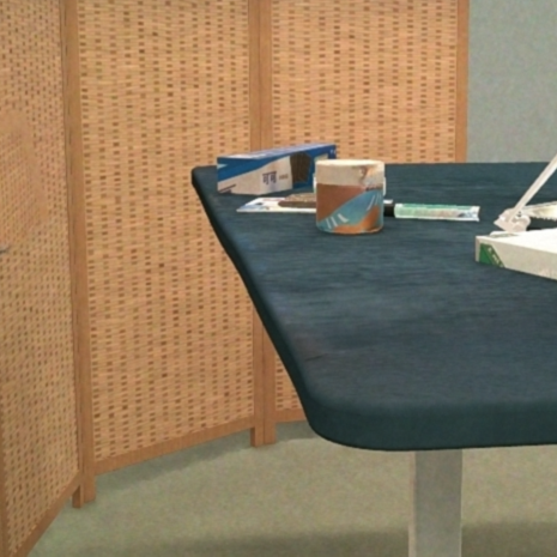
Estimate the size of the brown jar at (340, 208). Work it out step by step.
Actual size ≈ 7.1 cm
Endpoints: (316, 208), (383, 208)
Apparent size = 383 - 316 = 67 px
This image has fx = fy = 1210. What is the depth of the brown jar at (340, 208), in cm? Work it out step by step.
Depth = focal length · actual size / apparent size = 1210 · 7.1 / 67 = 128.2 cm
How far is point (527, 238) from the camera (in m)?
1.091
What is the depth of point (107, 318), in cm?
245.5
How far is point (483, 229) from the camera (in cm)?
130.9
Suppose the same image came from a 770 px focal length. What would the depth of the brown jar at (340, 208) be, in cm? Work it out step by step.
Depth = focal length · actual size / apparent size = 770 · 7.1 / 67 = 81.6 cm
